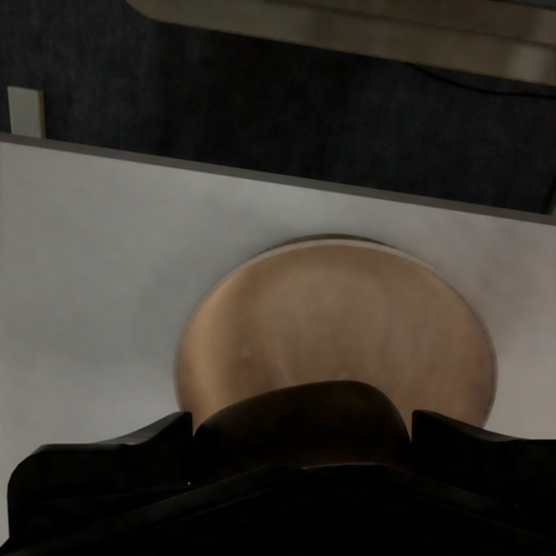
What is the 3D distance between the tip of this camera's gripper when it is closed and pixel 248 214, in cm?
12.9

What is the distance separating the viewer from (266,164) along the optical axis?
0.983m

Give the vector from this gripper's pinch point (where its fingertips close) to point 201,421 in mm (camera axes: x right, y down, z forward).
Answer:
(-47, 12, 61)

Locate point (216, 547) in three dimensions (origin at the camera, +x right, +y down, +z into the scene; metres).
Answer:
(-0.010, 0.045, 0.076)

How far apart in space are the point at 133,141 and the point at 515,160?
80.4 centimetres

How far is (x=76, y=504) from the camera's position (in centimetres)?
9.2

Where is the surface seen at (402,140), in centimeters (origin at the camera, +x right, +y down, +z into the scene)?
(25.6, -28.4, 94.7)

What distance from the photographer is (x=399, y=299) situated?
25.5 cm

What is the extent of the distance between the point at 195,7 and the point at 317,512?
49.4cm

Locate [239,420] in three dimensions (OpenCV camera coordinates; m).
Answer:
(-0.012, 0.045, 0.145)

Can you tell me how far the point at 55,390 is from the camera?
312mm

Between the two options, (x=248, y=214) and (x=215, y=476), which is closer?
(x=215, y=476)

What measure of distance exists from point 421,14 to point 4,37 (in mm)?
864

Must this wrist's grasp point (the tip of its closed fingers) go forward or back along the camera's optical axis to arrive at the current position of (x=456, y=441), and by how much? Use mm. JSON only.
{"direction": "back", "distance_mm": 40}

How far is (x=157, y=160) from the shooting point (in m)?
0.254

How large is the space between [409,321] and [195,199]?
0.451 ft

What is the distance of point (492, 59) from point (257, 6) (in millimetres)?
238

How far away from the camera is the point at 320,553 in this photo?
0.063m

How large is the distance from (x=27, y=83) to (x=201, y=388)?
97.1cm

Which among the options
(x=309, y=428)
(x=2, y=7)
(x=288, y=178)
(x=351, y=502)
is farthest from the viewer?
(x=2, y=7)

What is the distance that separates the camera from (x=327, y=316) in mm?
272

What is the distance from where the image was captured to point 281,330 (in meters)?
0.275

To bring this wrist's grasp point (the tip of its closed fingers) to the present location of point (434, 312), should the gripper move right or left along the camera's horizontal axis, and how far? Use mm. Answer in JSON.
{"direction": "right", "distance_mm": 73}

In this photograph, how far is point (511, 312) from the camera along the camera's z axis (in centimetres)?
26.8

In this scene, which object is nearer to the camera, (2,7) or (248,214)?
(248,214)

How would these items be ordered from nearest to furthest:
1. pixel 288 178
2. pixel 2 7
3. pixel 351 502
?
pixel 351 502
pixel 288 178
pixel 2 7

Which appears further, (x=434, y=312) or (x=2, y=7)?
(x=2, y=7)
